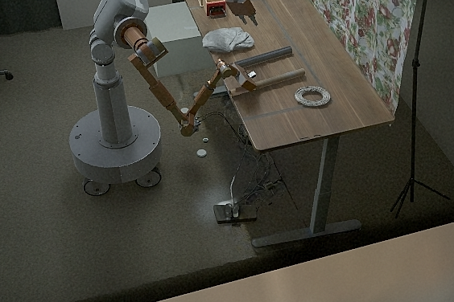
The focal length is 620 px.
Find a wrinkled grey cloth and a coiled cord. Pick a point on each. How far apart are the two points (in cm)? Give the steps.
Wrinkled grey cloth: at (224, 42), depth: about 341.4 cm
Coiled cord: at (310, 88), depth: about 320.5 cm
Difference across the image: about 52.9 cm
Depth difference = 341.4 - 320.5 = 20.9 cm
Distance = sqrt(difference across the image^2 + depth difference^2) = sqrt(52.9^2 + 20.9^2) = 56.9 cm
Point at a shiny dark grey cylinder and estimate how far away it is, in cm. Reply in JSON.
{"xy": [252, 61], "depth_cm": 333.1}
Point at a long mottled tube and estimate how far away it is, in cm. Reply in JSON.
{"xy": [278, 79], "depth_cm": 322.1}
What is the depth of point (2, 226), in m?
3.619
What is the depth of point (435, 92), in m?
4.605
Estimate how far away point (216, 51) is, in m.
3.435
